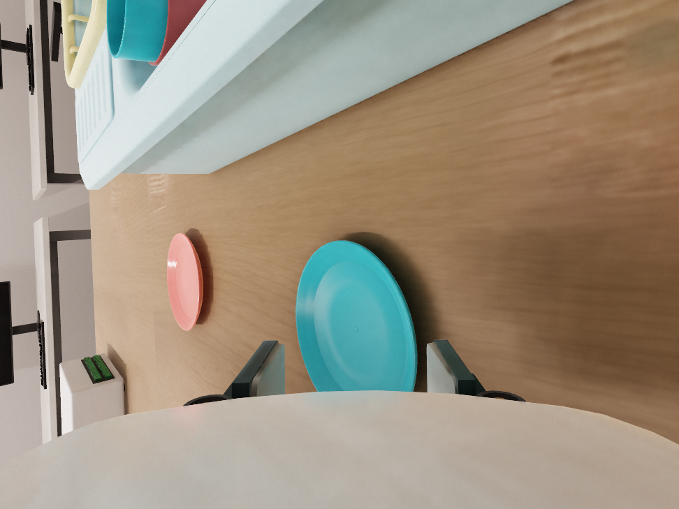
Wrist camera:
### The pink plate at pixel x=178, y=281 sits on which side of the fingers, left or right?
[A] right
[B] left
B

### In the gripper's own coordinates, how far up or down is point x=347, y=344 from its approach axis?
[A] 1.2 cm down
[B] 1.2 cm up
A

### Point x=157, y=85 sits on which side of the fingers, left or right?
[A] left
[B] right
A

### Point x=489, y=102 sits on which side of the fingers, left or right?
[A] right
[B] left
A

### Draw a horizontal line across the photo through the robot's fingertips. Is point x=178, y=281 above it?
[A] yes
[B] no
A

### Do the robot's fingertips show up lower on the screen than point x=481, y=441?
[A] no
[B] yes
A

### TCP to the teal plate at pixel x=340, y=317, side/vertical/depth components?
0.9 cm to the left, 0.3 cm up, 8.7 cm forward

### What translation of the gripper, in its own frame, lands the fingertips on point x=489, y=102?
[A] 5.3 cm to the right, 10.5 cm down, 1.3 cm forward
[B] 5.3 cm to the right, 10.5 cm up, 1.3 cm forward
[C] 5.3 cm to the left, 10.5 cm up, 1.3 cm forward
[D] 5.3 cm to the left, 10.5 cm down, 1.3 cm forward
B

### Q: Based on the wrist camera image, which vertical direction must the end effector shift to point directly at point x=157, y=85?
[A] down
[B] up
B

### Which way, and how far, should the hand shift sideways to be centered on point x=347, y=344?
0.5 cm to the left

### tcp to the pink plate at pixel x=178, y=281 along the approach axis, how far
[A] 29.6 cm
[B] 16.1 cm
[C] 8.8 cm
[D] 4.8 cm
A

